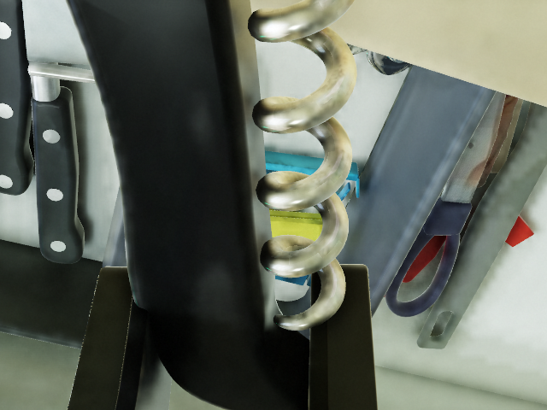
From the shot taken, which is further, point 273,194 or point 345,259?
point 345,259

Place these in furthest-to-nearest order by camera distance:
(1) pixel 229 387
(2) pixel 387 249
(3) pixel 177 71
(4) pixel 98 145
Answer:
(4) pixel 98 145, (2) pixel 387 249, (1) pixel 229 387, (3) pixel 177 71

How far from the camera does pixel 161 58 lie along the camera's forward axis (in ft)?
0.220

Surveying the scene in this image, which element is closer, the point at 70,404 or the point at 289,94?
the point at 70,404

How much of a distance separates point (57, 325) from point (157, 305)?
0.317 metres

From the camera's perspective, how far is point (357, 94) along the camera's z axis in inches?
13.66

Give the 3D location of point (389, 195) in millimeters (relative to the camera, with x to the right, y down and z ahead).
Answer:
(52, -4, 348)

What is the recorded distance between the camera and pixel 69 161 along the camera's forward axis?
357mm

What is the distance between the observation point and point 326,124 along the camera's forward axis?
0.076 m

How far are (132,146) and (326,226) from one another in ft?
0.071

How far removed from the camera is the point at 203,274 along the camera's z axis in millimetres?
84

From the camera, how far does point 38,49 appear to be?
12.54 inches

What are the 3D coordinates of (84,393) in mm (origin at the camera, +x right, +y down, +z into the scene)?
(-20, 20, 82)

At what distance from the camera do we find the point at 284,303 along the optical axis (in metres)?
0.431

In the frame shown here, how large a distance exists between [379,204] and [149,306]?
0.904 feet

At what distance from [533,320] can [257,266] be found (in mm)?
393

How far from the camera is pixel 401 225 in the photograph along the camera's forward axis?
0.337m

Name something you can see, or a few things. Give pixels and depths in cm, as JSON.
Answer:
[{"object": "corkscrew", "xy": [179, 201], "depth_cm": 7.8}, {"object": "grey spatula", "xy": [504, 207], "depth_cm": 37.6}]
